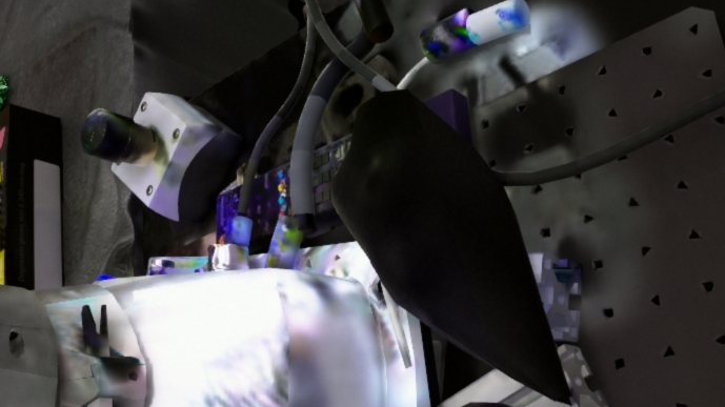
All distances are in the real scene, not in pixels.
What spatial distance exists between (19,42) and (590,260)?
31.26 inches

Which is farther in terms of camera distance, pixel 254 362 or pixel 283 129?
pixel 283 129

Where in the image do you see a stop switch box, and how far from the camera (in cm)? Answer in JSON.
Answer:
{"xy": [159, 171], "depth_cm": 64.8}

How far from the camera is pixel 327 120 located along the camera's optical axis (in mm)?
596

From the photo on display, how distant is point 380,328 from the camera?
43.8 cm

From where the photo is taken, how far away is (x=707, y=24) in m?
0.425

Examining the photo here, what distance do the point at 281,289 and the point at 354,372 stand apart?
0.053m

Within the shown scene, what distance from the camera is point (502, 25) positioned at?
510 millimetres

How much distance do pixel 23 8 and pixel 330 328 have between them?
0.769 meters

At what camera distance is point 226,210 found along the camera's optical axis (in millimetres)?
614

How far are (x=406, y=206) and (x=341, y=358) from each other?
8.0 centimetres

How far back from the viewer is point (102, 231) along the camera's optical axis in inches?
31.23

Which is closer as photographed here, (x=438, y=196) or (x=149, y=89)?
(x=438, y=196)

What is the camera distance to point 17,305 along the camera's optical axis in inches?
15.58

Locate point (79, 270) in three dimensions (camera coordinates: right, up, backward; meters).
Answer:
(-0.263, -0.063, -0.800)

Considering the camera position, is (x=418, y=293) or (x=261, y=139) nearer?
(x=418, y=293)

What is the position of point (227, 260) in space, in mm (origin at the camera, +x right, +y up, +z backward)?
(-72, -30, -459)

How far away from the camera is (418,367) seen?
42.0cm
